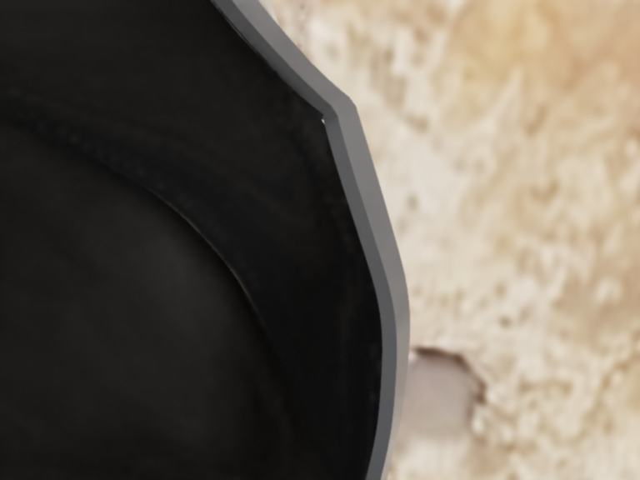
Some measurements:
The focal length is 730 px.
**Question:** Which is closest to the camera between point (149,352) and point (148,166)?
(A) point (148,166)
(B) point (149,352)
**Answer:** A

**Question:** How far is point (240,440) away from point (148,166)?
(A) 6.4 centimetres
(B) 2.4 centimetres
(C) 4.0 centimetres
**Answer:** A

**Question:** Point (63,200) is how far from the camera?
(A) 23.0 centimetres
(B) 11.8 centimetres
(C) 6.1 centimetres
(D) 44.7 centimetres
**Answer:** B

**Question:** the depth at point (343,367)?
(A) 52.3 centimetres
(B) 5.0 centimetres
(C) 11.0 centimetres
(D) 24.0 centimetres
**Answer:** C

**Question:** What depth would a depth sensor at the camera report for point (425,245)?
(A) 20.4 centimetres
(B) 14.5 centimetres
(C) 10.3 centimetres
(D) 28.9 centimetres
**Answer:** B

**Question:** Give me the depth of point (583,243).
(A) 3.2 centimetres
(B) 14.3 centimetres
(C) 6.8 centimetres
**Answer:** B

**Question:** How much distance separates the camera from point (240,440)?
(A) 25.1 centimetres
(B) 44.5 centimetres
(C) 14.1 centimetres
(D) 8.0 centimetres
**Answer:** C

